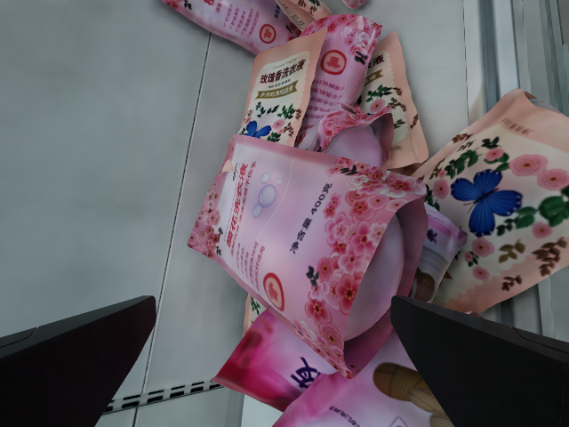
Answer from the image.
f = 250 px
How far is the pink pouch located at (328, 238) from me, looking through this camera? Give it in millimetres.
=> approximately 132 mm
Estimate the distance from the camera to the spot at (140, 292). Give it in millimetres.
=> approximately 275 mm
camera to the spot at (122, 331) longer than camera to the peach pouch located at (271, 103)? Answer yes or no.
=> no
Is the gap between the camera and the spot at (269, 312) smaller than 400 mm? Answer yes or no.
=> yes
How far do you reckon the peach pouch located at (271, 103) is from the pink pouch located at (328, 238)? Give it in millimetres.
=> approximately 203 mm
Find which of the spot at (517, 81) and the spot at (402, 277) lies farther from the camera.
=> the spot at (517, 81)
closer to camera: the spot at (364, 207) or the spot at (157, 47)?
=> the spot at (364, 207)
